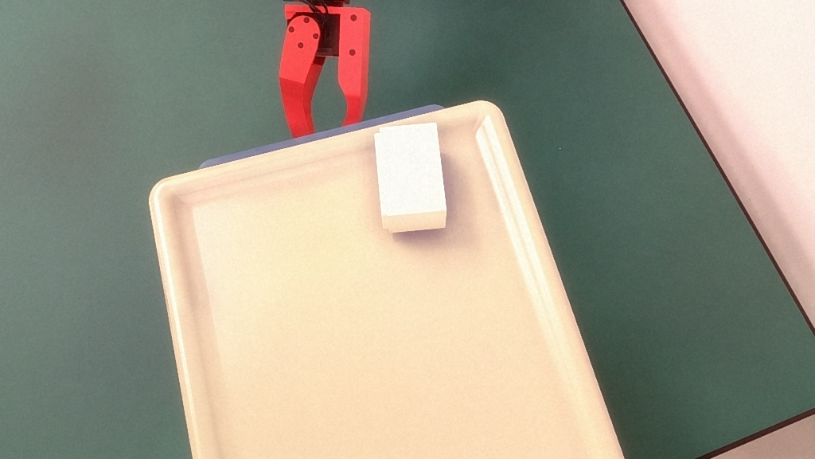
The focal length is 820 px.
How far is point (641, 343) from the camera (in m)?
0.430
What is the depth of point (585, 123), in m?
0.477
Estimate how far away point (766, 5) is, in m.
0.395
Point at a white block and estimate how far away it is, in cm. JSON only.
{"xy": [406, 193], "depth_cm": 26.1}
